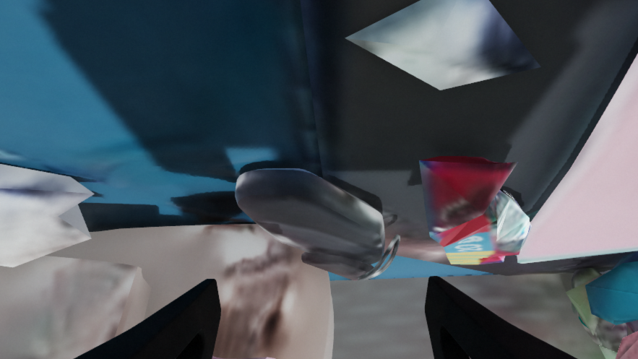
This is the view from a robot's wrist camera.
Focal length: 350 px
Camera distance of the candy wrapper at (463, 181)?
1) 2 cm 2) 5 cm 3) 10 cm
-> 3) 10 cm
Need to know if the white scrap at (447, 58) is further from the camera than the crumpled white paper at (14, 230).
1) No 2) Yes
-> 1) No
Is the spot at (325, 206) nearer than 8.2 cm to the camera or not?
1) Yes 2) No
-> 2) No
Straight-line distance, the candy wrapper at (463, 181) to the crumpled white paper at (14, 230)?
1) 15 cm 2) 25 cm
-> 1) 15 cm
